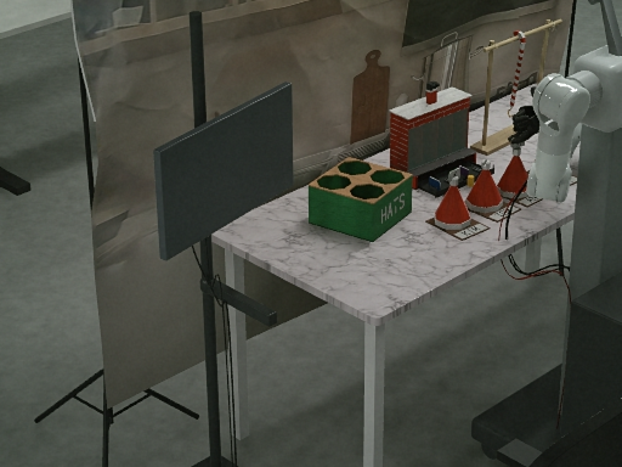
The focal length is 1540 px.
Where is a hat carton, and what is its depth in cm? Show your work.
Pixel: (366, 201)
Edge pixels: (308, 185), (410, 213)
Size in pixels = √((410 - 308)² + (213 - 185)²) = 106 px
True size ≈ 33.0 cm
Distance from the camera = focal length × true size / size in pixels = 1540 × 33.0 / 106 = 479.4 cm
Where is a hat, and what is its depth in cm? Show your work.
Pixel: (453, 213)
Edge pixels: (452, 179), (452, 229)
Size in pixels = 229 - 179 = 50 px
True size ≈ 15.0 cm
Distance from the camera = focal length × true size / size in pixels = 1540 × 15.0 / 50 = 462.0 cm
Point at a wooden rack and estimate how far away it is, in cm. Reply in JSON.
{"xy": [493, 145], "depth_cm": 502.2}
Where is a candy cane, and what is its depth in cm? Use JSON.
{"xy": [513, 97], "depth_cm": 502.3}
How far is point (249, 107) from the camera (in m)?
3.916
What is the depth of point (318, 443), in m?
4.865
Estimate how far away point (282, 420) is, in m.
4.978
